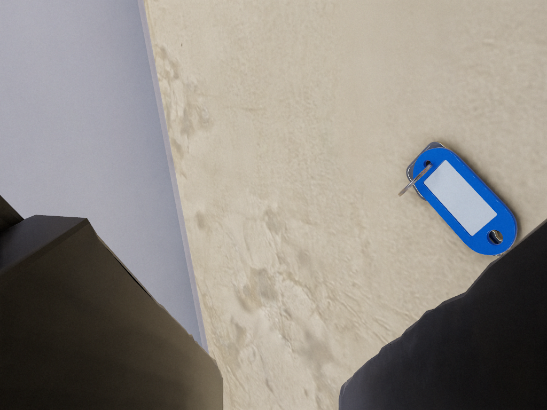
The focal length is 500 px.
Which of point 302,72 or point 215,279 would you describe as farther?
point 215,279

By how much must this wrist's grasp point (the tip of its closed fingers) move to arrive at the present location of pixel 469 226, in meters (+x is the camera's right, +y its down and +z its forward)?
(0.077, -0.014, 0.120)

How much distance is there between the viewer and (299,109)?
25.8cm

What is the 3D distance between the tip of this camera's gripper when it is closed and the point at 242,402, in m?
0.308

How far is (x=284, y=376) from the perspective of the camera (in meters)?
0.312

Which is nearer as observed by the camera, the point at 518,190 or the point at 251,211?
the point at 518,190

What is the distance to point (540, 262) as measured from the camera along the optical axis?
0.068 feet

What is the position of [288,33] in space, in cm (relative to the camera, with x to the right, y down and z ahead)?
(0.8, -8.8, 25.4)

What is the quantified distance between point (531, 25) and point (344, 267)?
0.137 m

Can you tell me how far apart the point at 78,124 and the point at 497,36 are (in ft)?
0.861

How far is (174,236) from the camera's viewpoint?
1.237 ft

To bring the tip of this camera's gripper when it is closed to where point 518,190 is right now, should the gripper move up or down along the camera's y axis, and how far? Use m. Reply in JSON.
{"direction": "up", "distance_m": 0.028}

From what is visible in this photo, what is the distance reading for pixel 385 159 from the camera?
0.736 ft

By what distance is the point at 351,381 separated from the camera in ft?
0.209

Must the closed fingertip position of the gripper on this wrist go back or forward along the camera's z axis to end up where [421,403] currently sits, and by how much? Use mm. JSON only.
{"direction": "back", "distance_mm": 37}

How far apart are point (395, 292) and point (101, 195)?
0.212 m

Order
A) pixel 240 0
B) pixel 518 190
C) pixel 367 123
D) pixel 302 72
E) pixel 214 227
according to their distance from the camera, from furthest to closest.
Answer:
1. pixel 214 227
2. pixel 240 0
3. pixel 302 72
4. pixel 367 123
5. pixel 518 190

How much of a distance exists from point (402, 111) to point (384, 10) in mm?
43

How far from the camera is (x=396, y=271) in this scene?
0.231 metres

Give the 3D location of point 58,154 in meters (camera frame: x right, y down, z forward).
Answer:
(-0.140, -0.033, 0.325)

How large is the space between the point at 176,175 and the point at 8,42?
135mm

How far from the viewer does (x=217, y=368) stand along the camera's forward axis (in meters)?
0.068

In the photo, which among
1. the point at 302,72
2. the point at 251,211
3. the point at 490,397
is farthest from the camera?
the point at 251,211

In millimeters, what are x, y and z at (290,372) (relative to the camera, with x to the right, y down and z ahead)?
(10, 103, 307)

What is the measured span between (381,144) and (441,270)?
0.061 metres

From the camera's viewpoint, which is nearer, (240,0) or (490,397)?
(490,397)

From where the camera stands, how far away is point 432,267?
21.6 centimetres
